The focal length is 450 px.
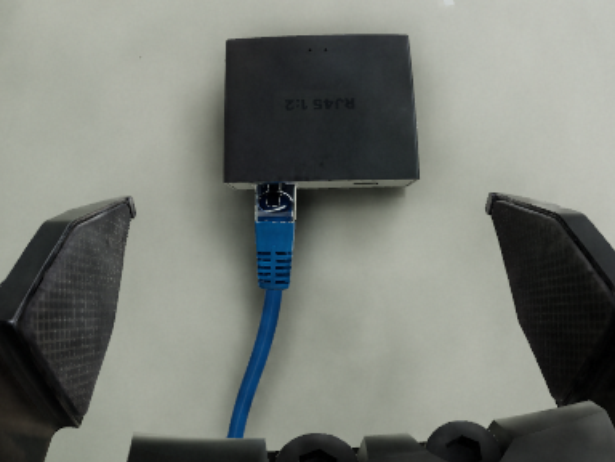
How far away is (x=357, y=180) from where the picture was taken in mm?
125

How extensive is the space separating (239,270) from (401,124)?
0.07 metres

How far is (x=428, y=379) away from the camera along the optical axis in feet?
0.47

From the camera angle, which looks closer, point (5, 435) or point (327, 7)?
point (5, 435)

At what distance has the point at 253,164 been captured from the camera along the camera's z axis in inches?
4.94

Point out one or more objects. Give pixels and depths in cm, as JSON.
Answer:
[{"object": "small black box", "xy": [324, 111], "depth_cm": 12.5}, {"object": "blue ethernet cable plug", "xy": [269, 212], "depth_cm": 13.3}]

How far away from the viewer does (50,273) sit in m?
0.06

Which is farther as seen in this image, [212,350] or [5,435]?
[212,350]

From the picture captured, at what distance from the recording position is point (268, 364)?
14.4 centimetres

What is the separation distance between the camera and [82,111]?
0.483ft

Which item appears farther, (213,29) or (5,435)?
(213,29)

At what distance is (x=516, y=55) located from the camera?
0.14 metres

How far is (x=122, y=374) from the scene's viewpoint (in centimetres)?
14.5

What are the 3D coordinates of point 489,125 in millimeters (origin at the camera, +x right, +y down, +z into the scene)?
(62, -35, 143)

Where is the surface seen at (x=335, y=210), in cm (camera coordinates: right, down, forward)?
(0.9, -0.6, 14.4)

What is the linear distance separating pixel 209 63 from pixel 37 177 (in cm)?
7.7

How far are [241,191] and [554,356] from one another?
0.343ft

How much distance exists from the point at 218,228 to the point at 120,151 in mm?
45
